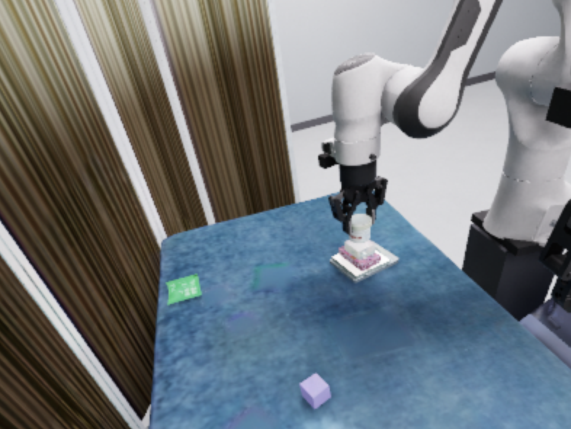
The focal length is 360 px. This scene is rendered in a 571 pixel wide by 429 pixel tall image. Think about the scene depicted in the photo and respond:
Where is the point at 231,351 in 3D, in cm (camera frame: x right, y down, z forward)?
(-12.0, 29.5, 71.8)

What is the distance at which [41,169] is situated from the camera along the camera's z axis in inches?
34.58

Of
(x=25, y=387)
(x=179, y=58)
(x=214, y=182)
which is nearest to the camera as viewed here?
(x=25, y=387)

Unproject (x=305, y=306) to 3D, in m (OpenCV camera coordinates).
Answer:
(0.038, 0.219, 0.811)

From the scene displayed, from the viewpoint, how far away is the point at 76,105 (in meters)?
1.01

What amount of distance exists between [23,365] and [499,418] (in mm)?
932

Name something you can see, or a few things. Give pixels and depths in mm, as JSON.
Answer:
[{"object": "digital scale", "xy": [339, 262], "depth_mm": 907}]

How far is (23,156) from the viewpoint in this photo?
835mm

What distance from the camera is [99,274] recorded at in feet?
3.38

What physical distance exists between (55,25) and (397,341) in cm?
112.2

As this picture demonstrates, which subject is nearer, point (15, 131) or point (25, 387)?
point (25, 387)

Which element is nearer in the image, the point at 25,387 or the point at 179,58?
the point at 25,387

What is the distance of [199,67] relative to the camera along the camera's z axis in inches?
60.85

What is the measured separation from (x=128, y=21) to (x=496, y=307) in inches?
53.79

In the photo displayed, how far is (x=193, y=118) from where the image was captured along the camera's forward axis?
62.88 inches

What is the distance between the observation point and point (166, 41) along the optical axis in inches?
57.15

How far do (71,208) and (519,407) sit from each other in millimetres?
1080

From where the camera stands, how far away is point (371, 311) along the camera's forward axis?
0.77 m
